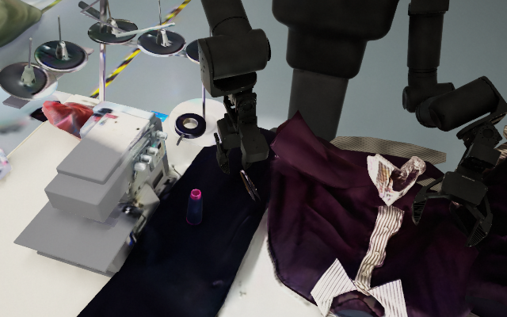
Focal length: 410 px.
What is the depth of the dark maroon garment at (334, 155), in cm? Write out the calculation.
Real size ≈ 38.3 cm
Opposite edges: (278, 133), (411, 186)
Apparent size = √((411 − 278)² + (186 − 133)²) = 143 px
Depth = focal length × real size ÷ apparent size = 410 × 38.3 ÷ 143 = 109.8 cm
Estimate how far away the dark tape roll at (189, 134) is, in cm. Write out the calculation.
Real size ≈ 8.5 cm
Opposite edges: (174, 126), (205, 126)
Apparent size = 205 − 174 = 31 px
Depth = focal length × real size ÷ apparent size = 410 × 8.5 ÷ 31 = 112.4 cm
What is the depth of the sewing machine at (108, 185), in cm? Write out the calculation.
Real size ≈ 39.4 cm
Opposite edges: (61, 261), (154, 112)
Apparent size = √((154 − 61)² + (261 − 112)²) = 176 px
Depth = focal length × real size ÷ apparent size = 410 × 39.4 ÷ 176 = 91.8 cm
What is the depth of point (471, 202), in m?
0.81
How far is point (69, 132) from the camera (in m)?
1.14
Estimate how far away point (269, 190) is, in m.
1.12
